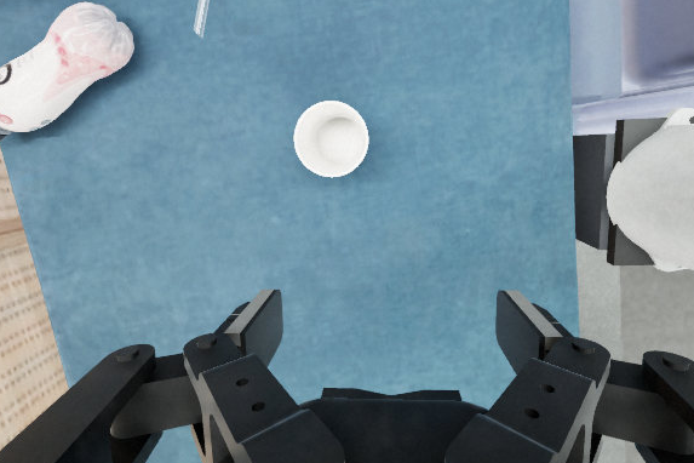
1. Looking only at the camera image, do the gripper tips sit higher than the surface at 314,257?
No.
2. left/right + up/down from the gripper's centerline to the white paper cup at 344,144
Jog 48 mm to the left and 71 mm up.
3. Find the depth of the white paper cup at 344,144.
421 mm.
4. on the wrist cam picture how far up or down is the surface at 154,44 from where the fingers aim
You need 190 mm up.
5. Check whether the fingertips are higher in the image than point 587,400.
Yes.
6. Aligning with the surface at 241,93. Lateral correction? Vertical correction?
173 mm to the left and 131 mm up should do it.
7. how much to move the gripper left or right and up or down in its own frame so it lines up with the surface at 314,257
To line the gripper up with the surface at 314,257 in its own frame, it should move 89 mm to the left and 72 mm down.
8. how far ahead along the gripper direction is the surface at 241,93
About 291 mm.
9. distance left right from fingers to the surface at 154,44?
276 mm to the left or so.
